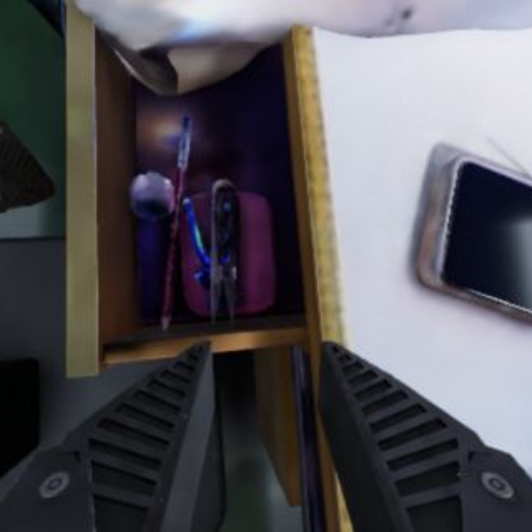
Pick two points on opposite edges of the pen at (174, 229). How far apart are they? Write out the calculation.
Physical size ~ 19.7 cm
Endpoints: (164, 328), (187, 116)
Size in pixels = sqrt((187 - 164)**2 + (328 - 116)**2) = 213 px
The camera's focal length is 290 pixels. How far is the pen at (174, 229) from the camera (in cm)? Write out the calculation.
Distance = focal length * physical size / size in pixels = 290 * 19.7 / 213 = 26.8 cm
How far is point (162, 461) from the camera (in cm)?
5.8
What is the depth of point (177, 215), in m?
0.265
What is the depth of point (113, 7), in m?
0.183
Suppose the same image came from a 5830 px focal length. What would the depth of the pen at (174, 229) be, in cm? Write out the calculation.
Distance = focal length * physical size / size in pixels = 5830 * 19.7 / 213 = 539.2 cm
